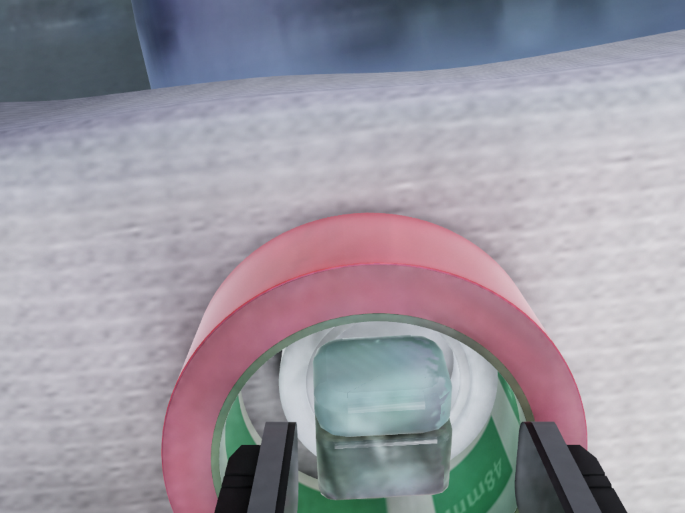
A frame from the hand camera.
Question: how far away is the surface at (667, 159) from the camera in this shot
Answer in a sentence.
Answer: Its depth is about 206 mm.

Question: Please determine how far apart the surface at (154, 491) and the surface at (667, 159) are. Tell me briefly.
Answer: Estimated: 180 mm.

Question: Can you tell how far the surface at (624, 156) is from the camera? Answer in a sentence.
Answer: Its depth is about 205 mm.

